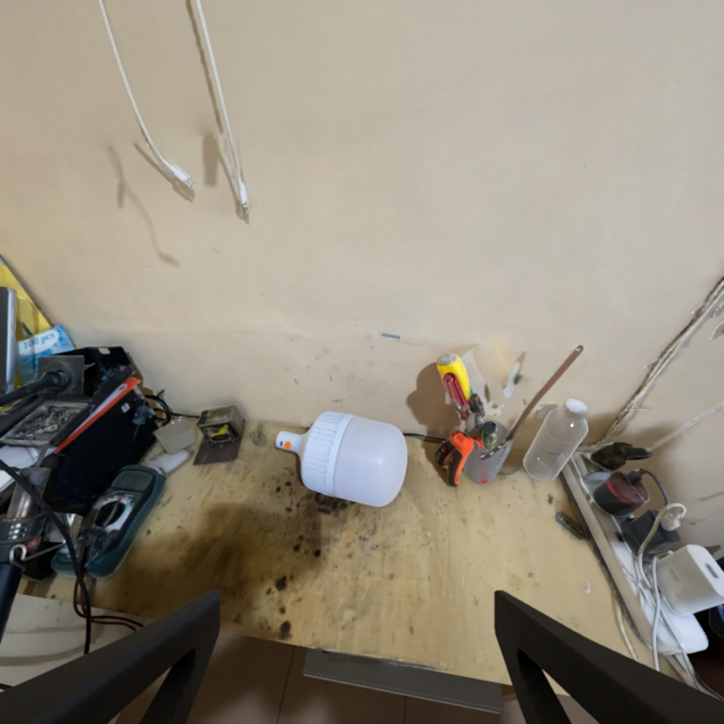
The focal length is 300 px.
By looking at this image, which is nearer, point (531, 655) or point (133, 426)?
point (531, 655)

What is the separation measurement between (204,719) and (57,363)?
1.003m

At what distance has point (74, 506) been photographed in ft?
1.427

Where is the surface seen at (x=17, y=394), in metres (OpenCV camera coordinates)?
(-0.433, 0.041, 0.382)

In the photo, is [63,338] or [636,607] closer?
[636,607]

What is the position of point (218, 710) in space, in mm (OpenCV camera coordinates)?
(-385, 932, 812)

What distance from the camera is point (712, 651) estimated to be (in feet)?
2.078

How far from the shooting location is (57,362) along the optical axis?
45.3 centimetres

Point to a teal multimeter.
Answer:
(119, 528)

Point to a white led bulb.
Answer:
(353, 452)

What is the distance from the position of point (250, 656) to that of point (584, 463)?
106.1 centimetres

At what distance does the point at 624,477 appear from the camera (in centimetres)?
44.4

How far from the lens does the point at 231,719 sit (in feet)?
2.623

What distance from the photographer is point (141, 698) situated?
0.830 m

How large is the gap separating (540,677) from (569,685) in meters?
0.023

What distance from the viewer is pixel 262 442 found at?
0.583 m

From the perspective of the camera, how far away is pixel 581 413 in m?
0.433

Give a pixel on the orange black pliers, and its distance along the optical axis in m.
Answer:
(453, 463), 0.479 m

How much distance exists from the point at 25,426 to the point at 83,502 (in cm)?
13.5

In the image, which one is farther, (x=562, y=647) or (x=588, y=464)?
(x=588, y=464)

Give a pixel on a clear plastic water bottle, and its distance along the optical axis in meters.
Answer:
(555, 430), 0.457 meters
